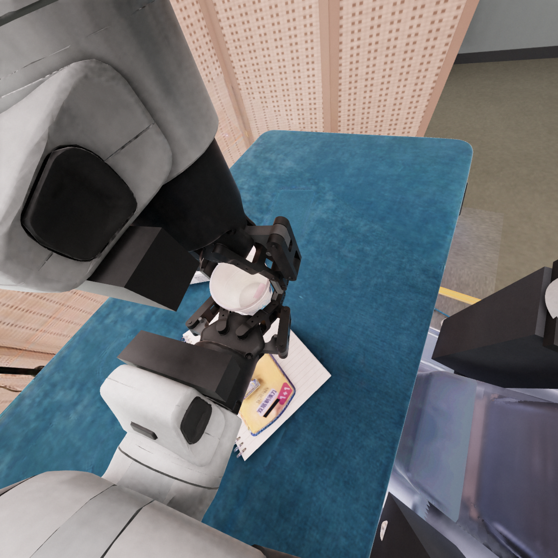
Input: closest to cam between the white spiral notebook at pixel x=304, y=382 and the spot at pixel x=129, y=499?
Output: the spot at pixel x=129, y=499
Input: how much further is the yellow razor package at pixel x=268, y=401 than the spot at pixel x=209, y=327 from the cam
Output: 7.0cm
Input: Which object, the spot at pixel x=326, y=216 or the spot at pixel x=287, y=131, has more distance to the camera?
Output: the spot at pixel x=287, y=131
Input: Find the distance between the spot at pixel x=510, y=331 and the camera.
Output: 34.9cm
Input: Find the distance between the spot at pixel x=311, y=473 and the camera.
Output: 27.4cm
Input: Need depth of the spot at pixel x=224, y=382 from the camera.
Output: 13.6cm
